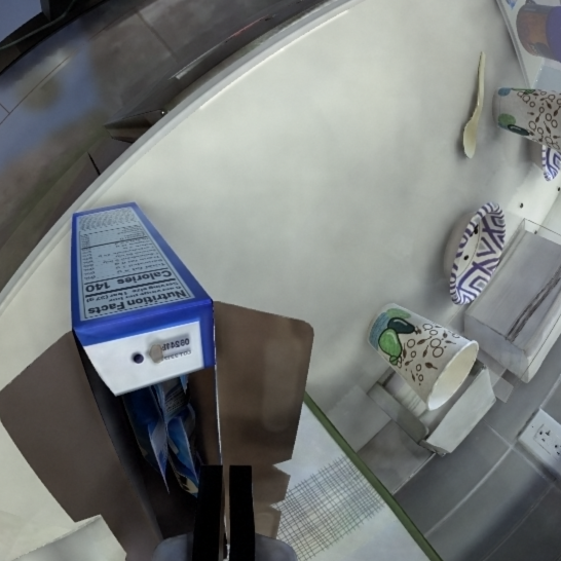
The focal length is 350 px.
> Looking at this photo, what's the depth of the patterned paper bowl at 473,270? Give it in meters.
0.474 meters
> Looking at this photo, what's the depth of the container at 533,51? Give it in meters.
0.328 meters
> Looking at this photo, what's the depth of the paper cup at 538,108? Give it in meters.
0.307 meters
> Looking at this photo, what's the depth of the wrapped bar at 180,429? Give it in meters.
0.152 meters
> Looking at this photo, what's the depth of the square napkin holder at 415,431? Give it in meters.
0.402 meters
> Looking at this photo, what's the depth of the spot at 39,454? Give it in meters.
0.069 meters
